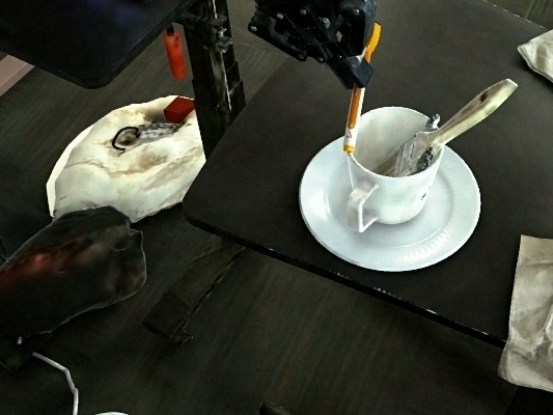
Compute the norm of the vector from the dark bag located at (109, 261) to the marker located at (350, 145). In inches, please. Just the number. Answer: 35.7
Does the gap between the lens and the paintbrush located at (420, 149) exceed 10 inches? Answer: yes
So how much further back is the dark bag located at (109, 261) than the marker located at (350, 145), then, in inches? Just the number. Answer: 31.5
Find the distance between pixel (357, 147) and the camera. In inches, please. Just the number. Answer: 29.4
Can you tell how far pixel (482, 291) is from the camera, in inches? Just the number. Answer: 27.8
